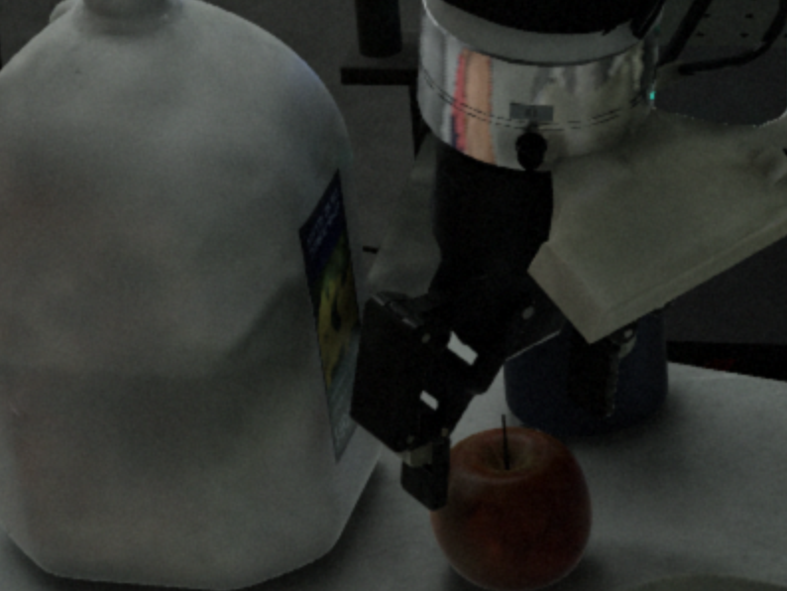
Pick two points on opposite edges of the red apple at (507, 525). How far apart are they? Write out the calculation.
Actual size ≈ 6.7 cm
Edges: (486, 588), (541, 432)
Size in the image = √((541 - 486)² + (588 - 432)²) = 165 px
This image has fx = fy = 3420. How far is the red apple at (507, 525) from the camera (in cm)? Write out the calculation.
Distance from the camera = focal length × actual size / size in the image = 3420 × 6.7 / 165 = 138.9 cm
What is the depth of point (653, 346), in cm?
147.7
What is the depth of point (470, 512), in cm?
136.2
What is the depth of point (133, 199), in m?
1.309
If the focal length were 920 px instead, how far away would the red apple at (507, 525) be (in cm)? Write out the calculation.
Distance from the camera = focal length × actual size / size in the image = 920 × 6.7 / 165 = 37.4 cm
